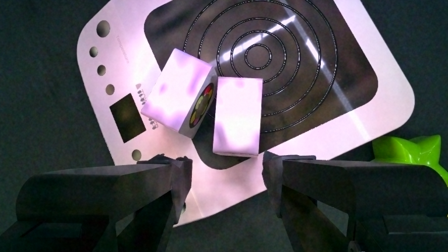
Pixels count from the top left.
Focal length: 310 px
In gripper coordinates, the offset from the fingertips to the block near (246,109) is 0.9cm right, 2.3cm up and 1.0cm forward.
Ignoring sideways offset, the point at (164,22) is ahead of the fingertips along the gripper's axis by 7.7cm.
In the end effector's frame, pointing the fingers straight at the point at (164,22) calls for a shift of 4.0cm left and 6.3cm up.
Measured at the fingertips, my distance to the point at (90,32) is 13.9cm.
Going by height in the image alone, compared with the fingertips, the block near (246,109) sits higher.
